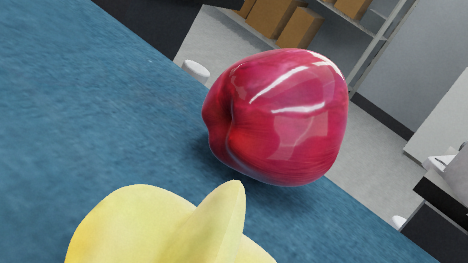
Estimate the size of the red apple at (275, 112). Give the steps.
True size ≈ 8.1 cm
Edges: (209, 90), (343, 135)
Apparent size = √((343 − 209)² + (135 − 90)²) = 141 px
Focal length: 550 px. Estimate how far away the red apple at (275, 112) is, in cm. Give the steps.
Depth = focal length × true size / apparent size = 550 × 8.1 / 141 = 31.6 cm
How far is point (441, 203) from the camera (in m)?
0.48
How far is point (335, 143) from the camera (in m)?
0.31
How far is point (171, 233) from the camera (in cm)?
16.0
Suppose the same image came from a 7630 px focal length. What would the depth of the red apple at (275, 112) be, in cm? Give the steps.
Depth = focal length × true size / apparent size = 7630 × 8.1 / 141 = 438.3 cm
